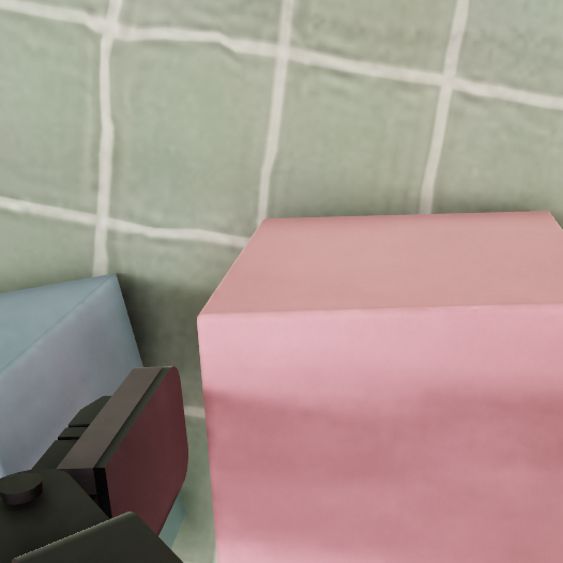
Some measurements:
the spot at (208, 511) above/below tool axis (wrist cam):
6.1 cm down
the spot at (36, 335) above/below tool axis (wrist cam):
0.7 cm up
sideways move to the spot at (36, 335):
7.6 cm to the left
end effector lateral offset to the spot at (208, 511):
5.5 cm to the left
